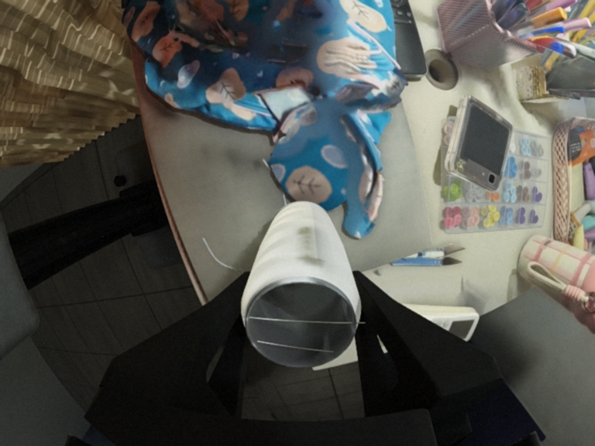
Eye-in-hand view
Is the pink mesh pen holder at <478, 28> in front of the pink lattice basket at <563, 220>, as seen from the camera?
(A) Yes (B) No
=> (A)
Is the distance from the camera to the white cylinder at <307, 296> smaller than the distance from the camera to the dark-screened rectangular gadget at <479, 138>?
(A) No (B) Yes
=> (B)
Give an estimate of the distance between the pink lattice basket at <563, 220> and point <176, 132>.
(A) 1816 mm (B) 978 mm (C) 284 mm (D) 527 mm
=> (D)
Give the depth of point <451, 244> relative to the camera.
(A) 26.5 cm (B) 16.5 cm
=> (A)
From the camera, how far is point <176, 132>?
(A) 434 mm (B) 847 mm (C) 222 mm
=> (C)
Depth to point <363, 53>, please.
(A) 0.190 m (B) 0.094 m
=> (A)
